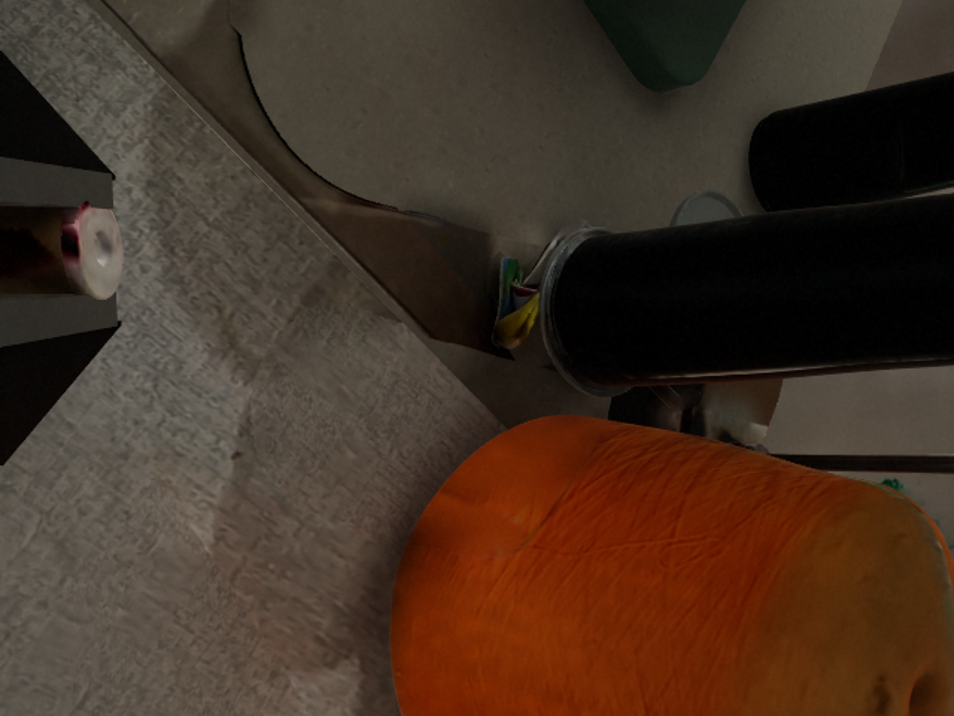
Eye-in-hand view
EE-frame vertical error the folded multicoloured scrap (centimeters):
3.3 down
shift to point the gripper at the tall black thread cone located at (720,319) (centimeters):
15.0 right, 2.7 down
remaining gripper advance to the folded multicoloured scrap (centimeters):
25.6
